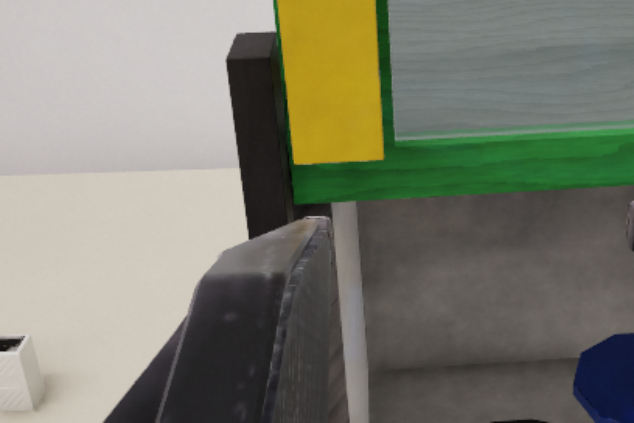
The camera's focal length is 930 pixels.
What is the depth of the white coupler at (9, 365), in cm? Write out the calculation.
Real size: about 3.8 cm
Opposite edges: (2, 336), (22, 410)
Size in pixels = sqrt((22 - 2)^2 + (410 - 336)^2) = 77 px
Distance from the camera = focal length * real size / size in pixels = 930 * 3.8 / 77 = 45.9 cm
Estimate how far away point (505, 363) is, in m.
0.355
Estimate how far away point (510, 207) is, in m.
0.326
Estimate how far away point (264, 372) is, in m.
0.067
